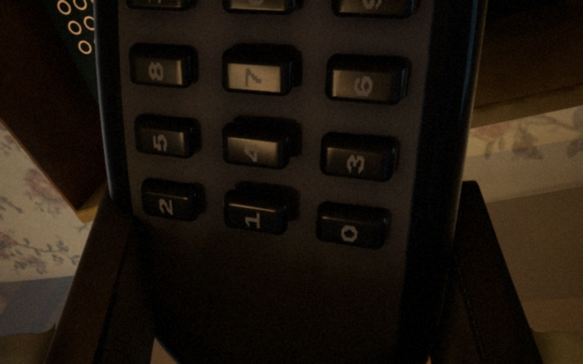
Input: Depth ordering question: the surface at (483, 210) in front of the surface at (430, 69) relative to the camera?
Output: no
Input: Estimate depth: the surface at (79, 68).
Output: 24.9 centimetres
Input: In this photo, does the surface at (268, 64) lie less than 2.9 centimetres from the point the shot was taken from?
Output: no
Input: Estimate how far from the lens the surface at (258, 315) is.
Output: 8.3 centimetres
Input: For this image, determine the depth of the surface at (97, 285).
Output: 7.1 centimetres
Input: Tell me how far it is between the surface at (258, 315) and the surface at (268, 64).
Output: 4.1 centimetres
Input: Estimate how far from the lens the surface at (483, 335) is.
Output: 6.6 centimetres
